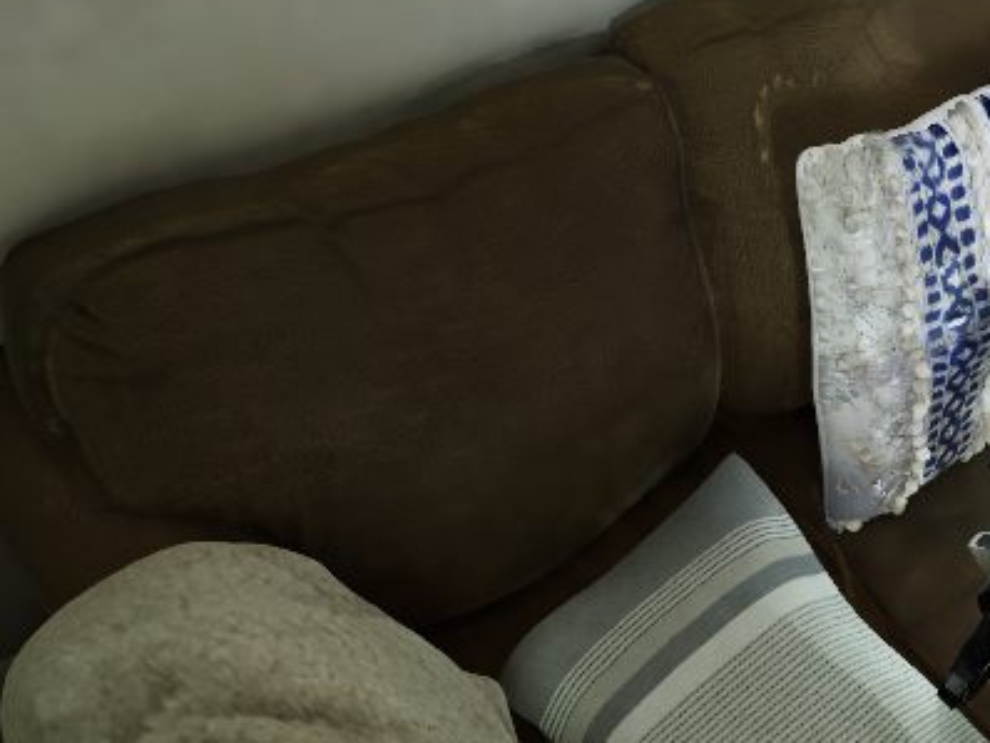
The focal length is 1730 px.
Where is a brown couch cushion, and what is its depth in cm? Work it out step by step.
Position in the image: (491, 294)
Opposite edges: (72, 474), (708, 277)
Size in pixels = sqrt((708 - 72)^2 + (474 - 277)^2) = 666 px
Physical size: about 68.2 cm
Distance = focal length * physical size / size in pixels = 1730 * 68.2 / 666 = 177.2 cm
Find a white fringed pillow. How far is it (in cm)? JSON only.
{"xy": [978, 202], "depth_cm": 187.2}
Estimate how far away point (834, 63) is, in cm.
198.6
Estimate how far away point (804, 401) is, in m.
2.06
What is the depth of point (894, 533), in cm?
196.0
